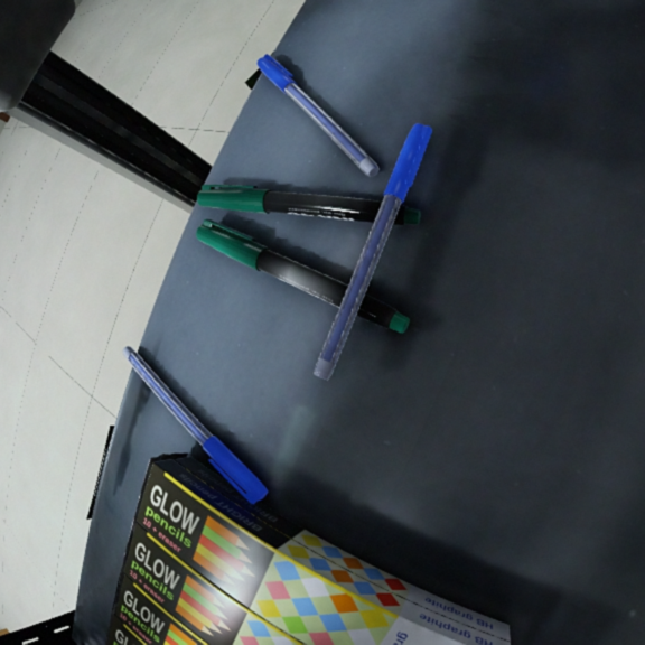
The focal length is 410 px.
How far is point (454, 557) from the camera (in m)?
0.17
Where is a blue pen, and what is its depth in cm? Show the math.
Location: (389, 216)
Edge pixels: (320, 378), (394, 196)
Span in pixels = √((394 − 320)² + (378 − 196)²) = 196 px
Actual span ≈ 9.4 cm
Distance = focal length × actual span / span in pixels = 410 × 9.4 / 196 = 19.7 cm
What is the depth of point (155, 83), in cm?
172.2
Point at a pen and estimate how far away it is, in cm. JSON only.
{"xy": [314, 287], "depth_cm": 20.6}
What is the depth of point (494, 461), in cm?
17.2
